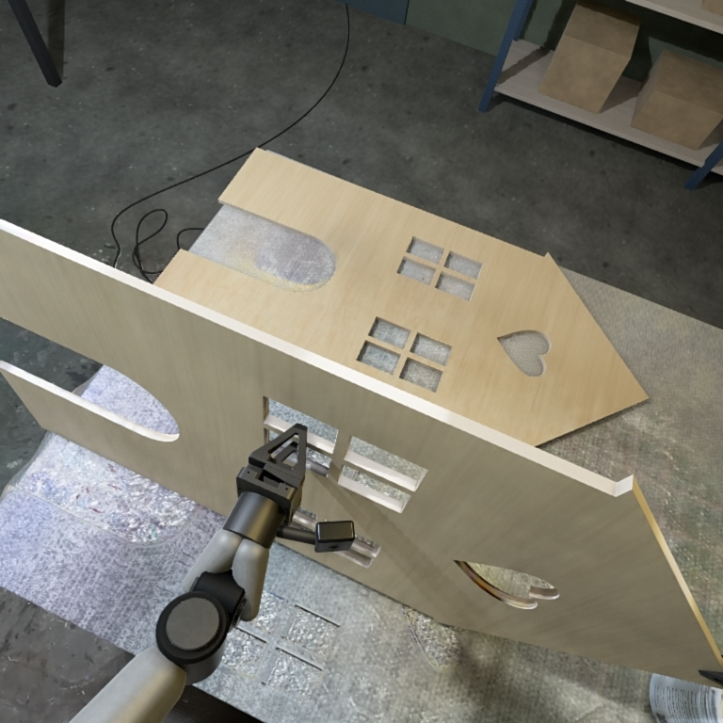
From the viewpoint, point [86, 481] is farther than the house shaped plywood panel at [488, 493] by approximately 18.6 in.
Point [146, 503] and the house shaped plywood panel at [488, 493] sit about 29.3 in from each other.
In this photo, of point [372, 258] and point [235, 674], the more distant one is point [372, 258].
